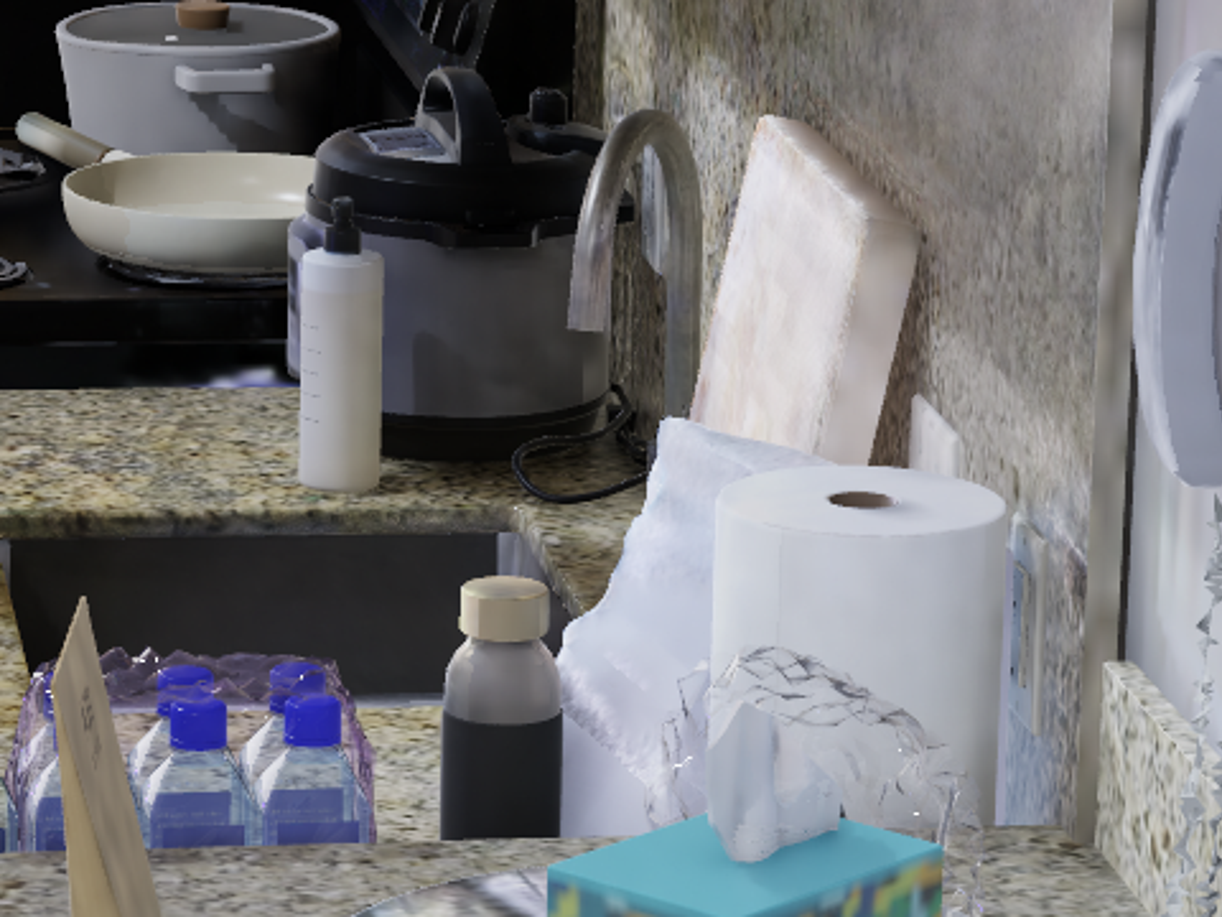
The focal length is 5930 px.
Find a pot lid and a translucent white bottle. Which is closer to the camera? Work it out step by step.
Pot lid: pixel (210, 21), depth ~ 529.6 cm
Translucent white bottle: pixel (342, 332), depth ~ 440.6 cm
Compare the depths: 440.6 < 529.6
Closer: translucent white bottle
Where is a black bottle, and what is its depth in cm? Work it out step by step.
Position in the image: (487, 796)
Edge pixels: (442, 708), (561, 708)
Size in the image = 561 - 442 = 119 px
Real size ~ 6.6 cm
Depth = focal length * real size / size in the image = 5930 * 6.6 / 119 = 328.9 cm
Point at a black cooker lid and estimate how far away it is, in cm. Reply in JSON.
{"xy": [388, 179], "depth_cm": 448.0}
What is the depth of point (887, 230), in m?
3.616
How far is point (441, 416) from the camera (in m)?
4.504
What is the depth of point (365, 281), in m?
4.403
